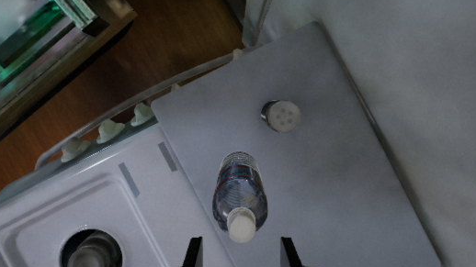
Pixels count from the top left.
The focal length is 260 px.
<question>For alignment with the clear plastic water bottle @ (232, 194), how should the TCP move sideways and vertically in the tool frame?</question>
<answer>0.7 centimetres to the left and 1.0 centimetres up to line up with the clear plastic water bottle @ (232, 194).</answer>
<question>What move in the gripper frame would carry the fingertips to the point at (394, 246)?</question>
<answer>The hand-frame displacement from the fingertips to the point at (394, 246) is 24.4 centimetres to the right, 13.3 centimetres down and 23.5 centimetres forward.</answer>
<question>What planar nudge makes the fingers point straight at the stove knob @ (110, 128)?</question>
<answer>You'd go 22.6 centimetres to the left and 4.5 centimetres up.</answer>
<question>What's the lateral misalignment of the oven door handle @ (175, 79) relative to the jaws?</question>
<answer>Best guess: 13.2 centimetres to the left.</answer>
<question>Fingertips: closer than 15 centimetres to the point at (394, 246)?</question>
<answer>no</answer>
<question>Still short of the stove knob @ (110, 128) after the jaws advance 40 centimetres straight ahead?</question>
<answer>no</answer>
